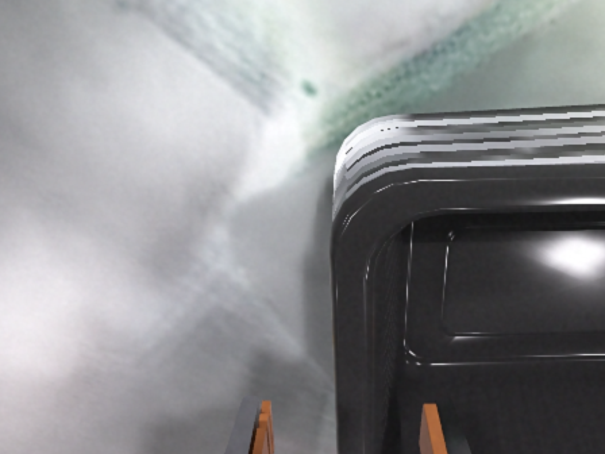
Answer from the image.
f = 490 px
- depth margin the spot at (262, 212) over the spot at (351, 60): 3.4 cm.
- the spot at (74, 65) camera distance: 20.9 cm.
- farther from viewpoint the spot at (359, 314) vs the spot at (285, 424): The spot at (285, 424).
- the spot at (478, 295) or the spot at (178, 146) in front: The spot at (478, 295).
